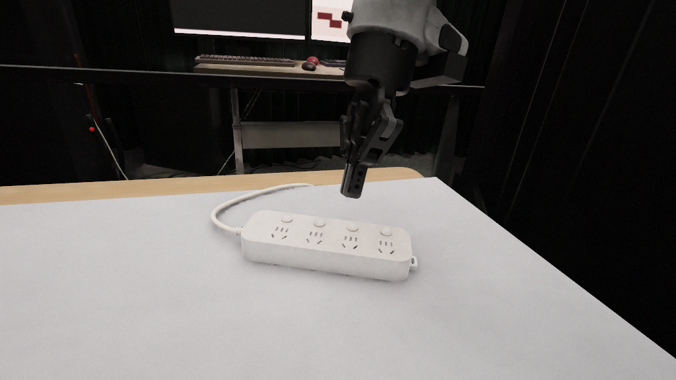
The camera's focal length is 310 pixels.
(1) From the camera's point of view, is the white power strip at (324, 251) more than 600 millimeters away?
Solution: No.
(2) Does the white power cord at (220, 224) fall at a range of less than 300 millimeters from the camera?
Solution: No.
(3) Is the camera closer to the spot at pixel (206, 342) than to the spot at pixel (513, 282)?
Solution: Yes.
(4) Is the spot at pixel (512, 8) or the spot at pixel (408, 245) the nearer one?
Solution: The spot at pixel (408, 245).
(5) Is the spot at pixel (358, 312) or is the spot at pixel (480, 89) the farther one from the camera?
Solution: The spot at pixel (480, 89).
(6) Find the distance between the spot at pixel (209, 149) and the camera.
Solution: 2089 millimeters.
